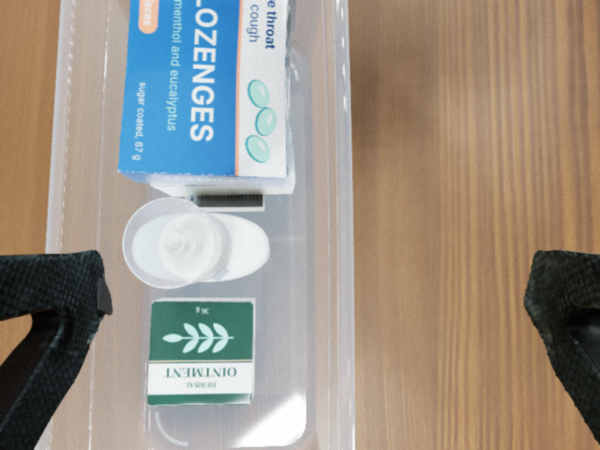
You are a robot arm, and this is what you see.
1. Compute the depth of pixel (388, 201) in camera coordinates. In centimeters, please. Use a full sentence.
Looking through the camera, pixel (388, 201) is about 27.0 cm away.
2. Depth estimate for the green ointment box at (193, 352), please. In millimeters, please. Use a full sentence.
The range from the camera to the green ointment box at (193, 352) is 229 mm.
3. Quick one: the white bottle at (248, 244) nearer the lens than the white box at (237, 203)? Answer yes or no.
yes
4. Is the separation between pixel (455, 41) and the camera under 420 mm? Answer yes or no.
yes
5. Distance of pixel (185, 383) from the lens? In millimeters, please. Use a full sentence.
The depth of pixel (185, 383) is 227 mm.
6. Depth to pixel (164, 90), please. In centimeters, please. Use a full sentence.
The depth of pixel (164, 90) is 18.0 cm.
